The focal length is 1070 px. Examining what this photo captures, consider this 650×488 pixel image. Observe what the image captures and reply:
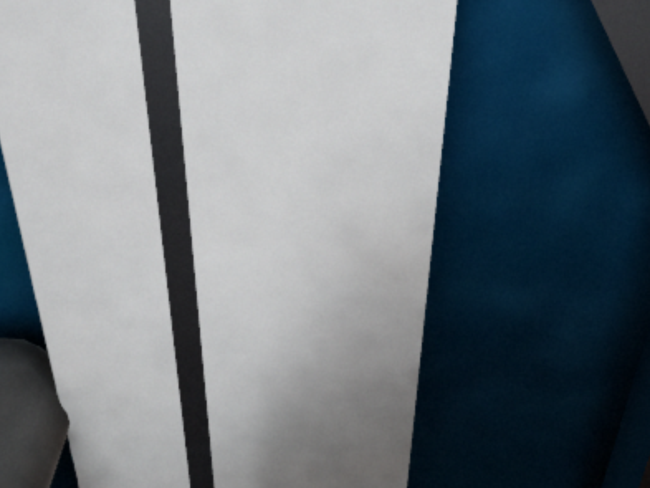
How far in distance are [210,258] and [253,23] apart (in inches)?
1.04

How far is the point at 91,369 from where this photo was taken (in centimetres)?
11.8

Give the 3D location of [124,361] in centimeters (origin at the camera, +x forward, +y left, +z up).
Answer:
(11.7, 2.2, -1.3)

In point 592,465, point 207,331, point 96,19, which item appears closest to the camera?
point 96,19

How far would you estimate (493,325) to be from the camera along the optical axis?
0.426ft

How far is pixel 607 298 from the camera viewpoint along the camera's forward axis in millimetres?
127

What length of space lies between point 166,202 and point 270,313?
0.058 feet

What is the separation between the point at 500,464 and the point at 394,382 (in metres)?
0.034

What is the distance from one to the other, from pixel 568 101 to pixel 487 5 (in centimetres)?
1.4

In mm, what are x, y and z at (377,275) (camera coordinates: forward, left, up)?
(110, -5, -3)

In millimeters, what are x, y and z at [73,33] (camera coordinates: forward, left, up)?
(92, 22, 18)

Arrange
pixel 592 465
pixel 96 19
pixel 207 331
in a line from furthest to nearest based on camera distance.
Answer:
1. pixel 592 465
2. pixel 207 331
3. pixel 96 19

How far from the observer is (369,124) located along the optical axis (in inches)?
3.88

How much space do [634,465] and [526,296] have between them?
0.091ft

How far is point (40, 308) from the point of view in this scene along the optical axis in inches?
4.42

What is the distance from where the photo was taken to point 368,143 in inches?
3.93

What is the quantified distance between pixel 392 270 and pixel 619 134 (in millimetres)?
28

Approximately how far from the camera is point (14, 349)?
0.123 metres

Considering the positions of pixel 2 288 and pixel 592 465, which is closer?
pixel 2 288

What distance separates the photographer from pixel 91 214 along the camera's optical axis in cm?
10.4

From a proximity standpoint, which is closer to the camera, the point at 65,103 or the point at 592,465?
the point at 65,103

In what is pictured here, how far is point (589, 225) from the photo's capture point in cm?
12.1

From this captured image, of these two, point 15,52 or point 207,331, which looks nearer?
point 15,52
